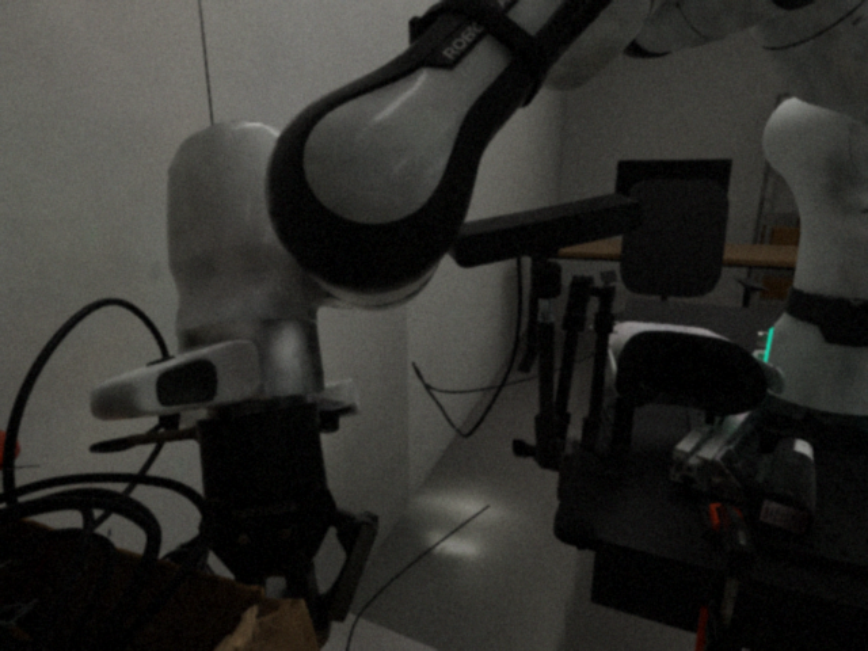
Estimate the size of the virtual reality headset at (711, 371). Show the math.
Actual size ~ 19.1 cm
Edge pixels: (606, 362), (786, 378)
Size in the image = sqrt((786 - 606)**2 + (378 - 362)**2) = 181 px
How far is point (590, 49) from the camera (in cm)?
33.4
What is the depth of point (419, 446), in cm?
189.5
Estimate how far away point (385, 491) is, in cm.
162.8
